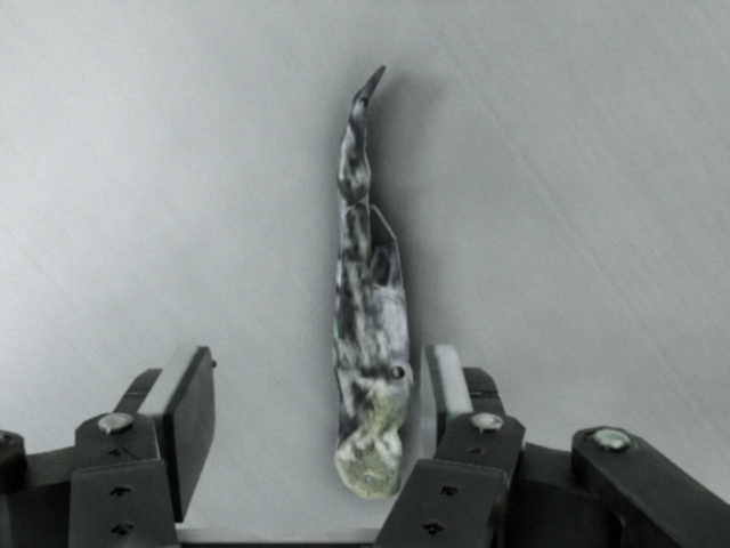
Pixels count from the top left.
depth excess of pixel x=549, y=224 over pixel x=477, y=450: 10 cm
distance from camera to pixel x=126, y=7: 22 cm
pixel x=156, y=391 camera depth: 15 cm
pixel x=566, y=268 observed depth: 23 cm
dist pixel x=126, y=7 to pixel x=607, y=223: 14 cm
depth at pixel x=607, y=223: 23 cm
